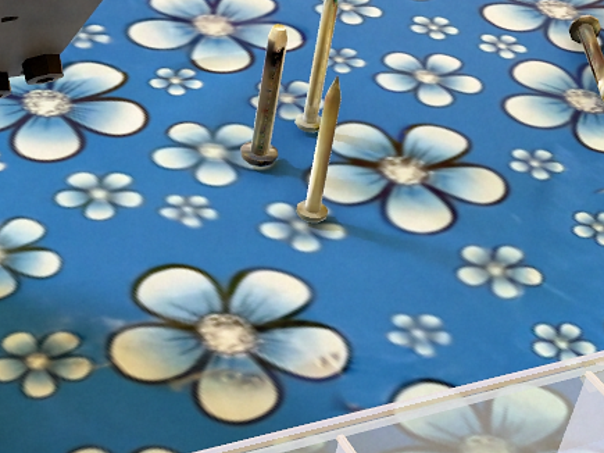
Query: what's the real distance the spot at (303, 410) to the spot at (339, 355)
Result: Roughly 25 millimetres.
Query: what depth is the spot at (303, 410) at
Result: 382 millimetres from the camera.
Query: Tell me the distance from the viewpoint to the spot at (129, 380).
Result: Maybe 381 millimetres.
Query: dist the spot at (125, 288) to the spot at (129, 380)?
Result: Just about 36 millimetres.
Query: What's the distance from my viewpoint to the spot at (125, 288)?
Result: It's 410 millimetres away.
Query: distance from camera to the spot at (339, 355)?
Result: Looks like 401 millimetres.
